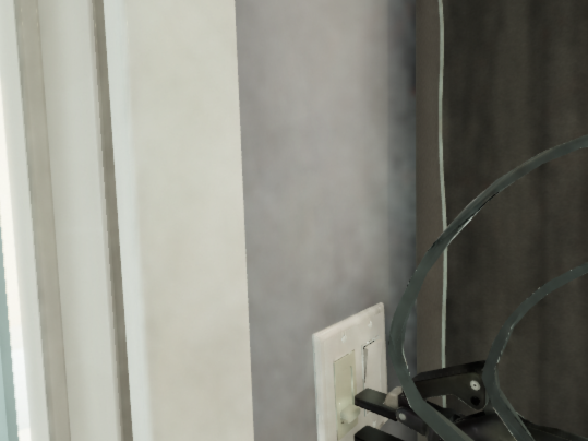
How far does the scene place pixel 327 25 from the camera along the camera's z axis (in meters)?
0.321

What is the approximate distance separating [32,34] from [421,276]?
0.728 feet

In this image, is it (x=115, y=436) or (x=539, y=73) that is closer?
(x=115, y=436)

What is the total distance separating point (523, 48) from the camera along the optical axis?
0.406m

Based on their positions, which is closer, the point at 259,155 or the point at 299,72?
the point at 259,155

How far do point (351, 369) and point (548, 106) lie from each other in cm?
32.6

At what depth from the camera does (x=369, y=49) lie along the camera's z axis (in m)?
0.377

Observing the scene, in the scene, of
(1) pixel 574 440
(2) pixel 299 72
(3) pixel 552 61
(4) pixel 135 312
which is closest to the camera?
(4) pixel 135 312

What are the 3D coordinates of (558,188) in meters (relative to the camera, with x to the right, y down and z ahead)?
(0.265, -0.032, 0.388)

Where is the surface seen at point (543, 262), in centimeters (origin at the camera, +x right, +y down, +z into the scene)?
(25.5, 4.3, 39.2)

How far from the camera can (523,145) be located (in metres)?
0.406

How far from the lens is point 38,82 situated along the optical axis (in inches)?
7.66

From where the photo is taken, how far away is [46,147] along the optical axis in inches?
7.73

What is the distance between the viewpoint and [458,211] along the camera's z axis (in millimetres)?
459

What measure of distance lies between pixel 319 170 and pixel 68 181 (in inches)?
7.12

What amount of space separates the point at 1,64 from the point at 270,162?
0.161 m

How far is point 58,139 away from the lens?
0.619 feet
